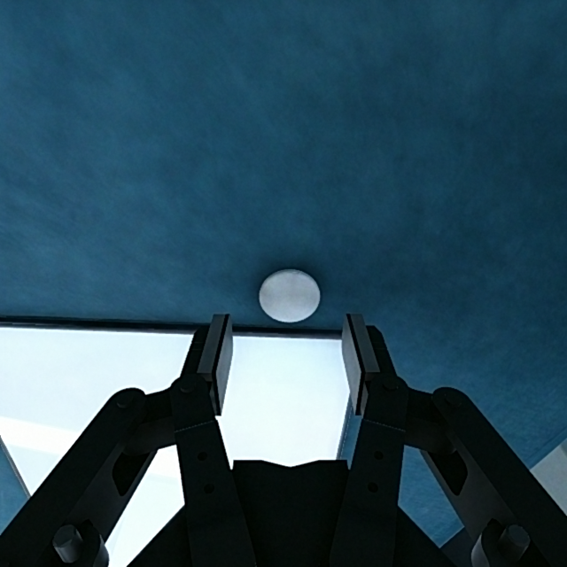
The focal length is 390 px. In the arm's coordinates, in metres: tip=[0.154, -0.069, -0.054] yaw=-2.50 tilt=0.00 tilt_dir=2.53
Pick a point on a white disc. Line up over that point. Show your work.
White disc: at (295, 301)
Spot straight below the gripper: (287, 307)
Gap right in the picture ~ 0.004 m
Gap up in the picture ~ 0.003 m
Picture right, in the arm's axes = (cos(yaw), sin(yaw)) = (cos(-2.50), sin(-2.50)) = (-0.801, -0.598)
Picture up, in the arm's axes = (-sin(yaw), cos(yaw)) = (0.598, -0.801)
Move = gap right * picture right + gap up * picture up = 0.004 * (-0.801, -0.598) + 0.003 * (0.598, -0.801) = (-0.001, -0.005) m
Target = tip + move = (0.154, -0.069) + (-0.001, -0.005) = (0.153, -0.074) m
Length of the move = sqrt((-0.001)**2 + (-0.005)**2) = 0.005 m
Lined up to begin with (within 0.02 m)? 0.005 < 0.02, so yes
